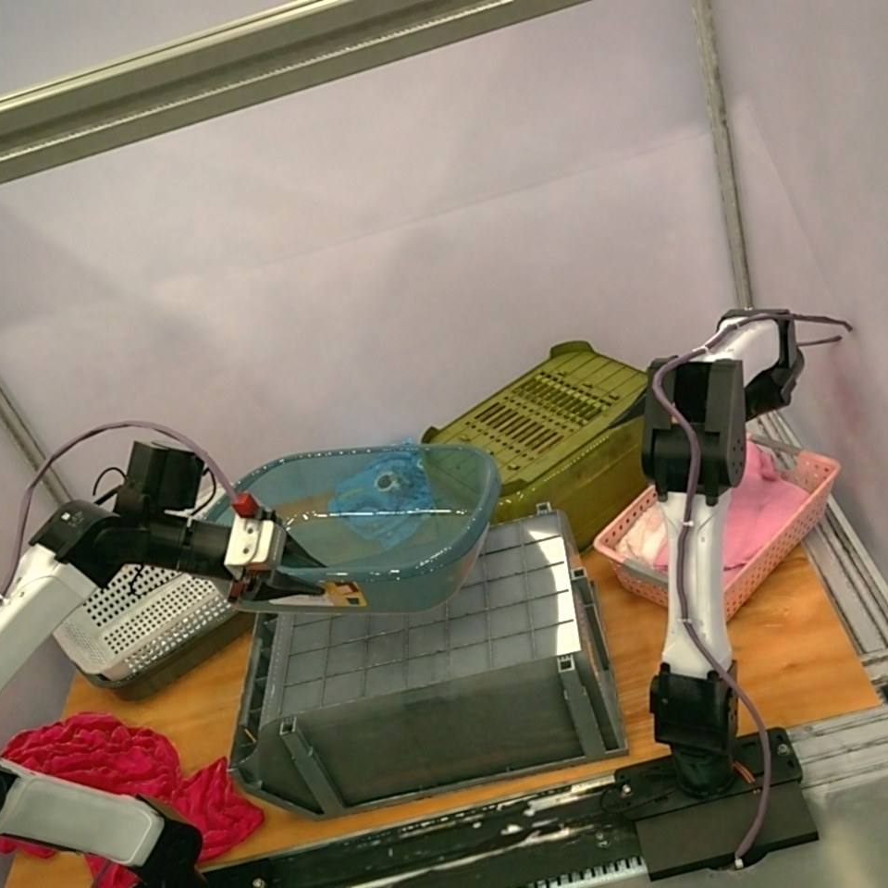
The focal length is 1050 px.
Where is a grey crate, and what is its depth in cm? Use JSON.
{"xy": [539, 637], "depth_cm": 118.7}
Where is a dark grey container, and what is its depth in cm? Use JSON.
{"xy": [148, 682], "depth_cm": 150.3}
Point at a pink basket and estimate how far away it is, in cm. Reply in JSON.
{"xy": [804, 509], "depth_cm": 135.5}
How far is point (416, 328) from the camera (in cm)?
170.5
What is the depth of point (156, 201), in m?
1.54
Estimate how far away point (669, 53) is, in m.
1.49
